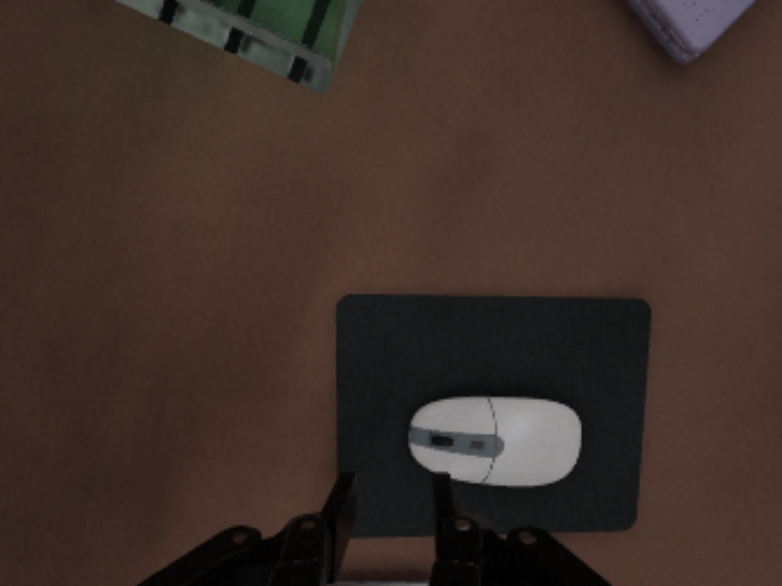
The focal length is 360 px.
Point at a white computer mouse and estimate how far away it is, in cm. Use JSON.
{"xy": [526, 442], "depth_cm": 22.1}
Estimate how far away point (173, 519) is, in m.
0.237
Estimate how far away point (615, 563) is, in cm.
26.0
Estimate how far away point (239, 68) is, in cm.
21.4
